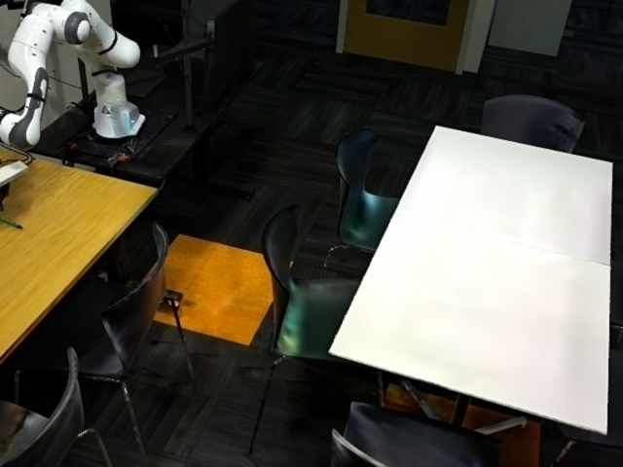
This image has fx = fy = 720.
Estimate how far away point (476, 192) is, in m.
2.802
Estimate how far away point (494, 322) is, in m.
2.199
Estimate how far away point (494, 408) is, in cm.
289.3
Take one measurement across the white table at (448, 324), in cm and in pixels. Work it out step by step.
True span ≈ 76.3 cm
Edges: (352, 301), (608, 363)
Apparent span = √((608 - 352)² + (363 - 301)²) = 263 px
